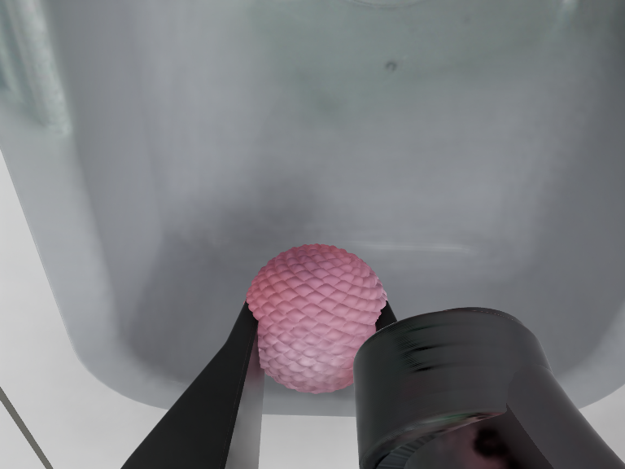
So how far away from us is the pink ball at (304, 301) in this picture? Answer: That's 147 millimeters.
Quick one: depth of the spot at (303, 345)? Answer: Looks like 146 millimeters.
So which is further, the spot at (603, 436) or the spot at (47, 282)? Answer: It's the spot at (603, 436).
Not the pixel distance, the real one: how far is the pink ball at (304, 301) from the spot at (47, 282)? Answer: About 77 millimeters.
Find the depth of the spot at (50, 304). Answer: The camera is 177 millimeters from the spot at (50, 304).
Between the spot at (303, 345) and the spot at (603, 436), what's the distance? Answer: approx 148 millimeters
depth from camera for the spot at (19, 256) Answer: Roughly 163 millimeters from the viewpoint.
